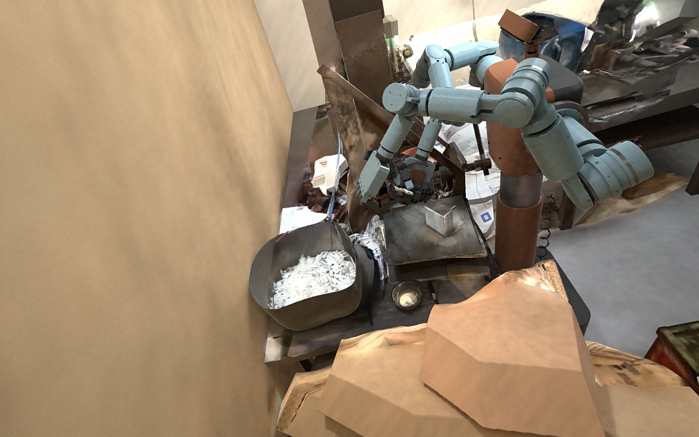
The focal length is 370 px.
Question: Is the dark basin seen at [324, 240] more distant from the camera than 0.9 meters?
Answer: yep

Question: Tell me how much more distant point [609, 96] is than the tan angular block seen at [538, 382]. Tell me briefly.
Answer: Point [609, 96] is farther by 1.04 meters.

Question: Is point [480, 127] more in the foreground than point [467, 277]?
Answer: nope

